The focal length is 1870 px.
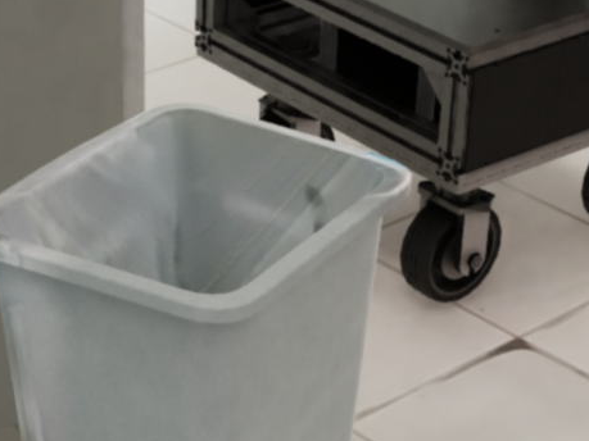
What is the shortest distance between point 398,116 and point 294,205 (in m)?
0.50

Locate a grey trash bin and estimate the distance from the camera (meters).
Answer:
[181,431], 1.598 meters

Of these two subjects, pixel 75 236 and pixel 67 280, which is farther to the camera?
pixel 75 236

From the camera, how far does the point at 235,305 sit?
150.3cm

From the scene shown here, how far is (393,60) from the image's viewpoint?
2.52 meters

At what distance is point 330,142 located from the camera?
1.77 m

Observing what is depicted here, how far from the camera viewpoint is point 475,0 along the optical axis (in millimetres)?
2241

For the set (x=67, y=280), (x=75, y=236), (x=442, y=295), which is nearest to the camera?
(x=67, y=280)

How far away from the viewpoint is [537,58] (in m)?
2.19

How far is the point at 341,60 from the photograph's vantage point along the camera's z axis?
251.5cm

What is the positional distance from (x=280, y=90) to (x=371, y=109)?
0.17 metres

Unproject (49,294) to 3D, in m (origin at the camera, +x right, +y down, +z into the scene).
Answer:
(-0.209, 0.063, 1.589)

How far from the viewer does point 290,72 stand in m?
2.39

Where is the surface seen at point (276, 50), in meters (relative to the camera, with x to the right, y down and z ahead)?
(-0.024, -0.220, 2.441)

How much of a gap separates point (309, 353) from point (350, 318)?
73 millimetres

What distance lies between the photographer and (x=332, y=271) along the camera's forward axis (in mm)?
1669

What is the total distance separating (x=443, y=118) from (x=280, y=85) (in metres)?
0.30
